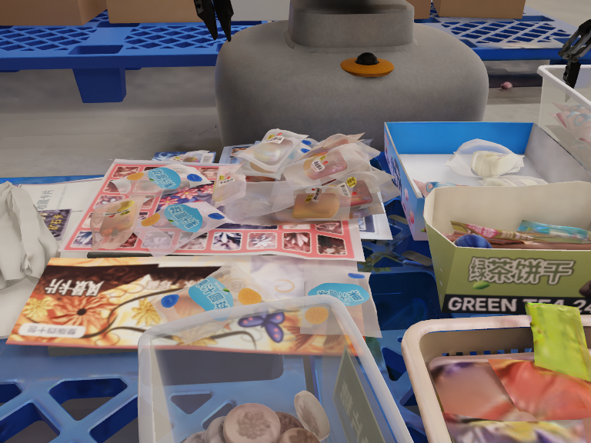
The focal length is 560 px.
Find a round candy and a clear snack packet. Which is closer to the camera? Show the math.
Round candy: pixel (318, 422), depth ≈ 44.6 cm
Clear snack packet: pixel (171, 172), depth ≈ 76.9 cm
Comparison: 44.6 < 76.9
Closer to the camera: round candy
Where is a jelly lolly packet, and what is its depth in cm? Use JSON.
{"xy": [320, 206], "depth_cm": 66.5}
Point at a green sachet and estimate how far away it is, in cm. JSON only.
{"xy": [555, 351], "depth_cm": 44.6}
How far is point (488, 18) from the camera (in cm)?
194.4
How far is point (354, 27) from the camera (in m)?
1.05
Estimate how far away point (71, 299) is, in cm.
58.6
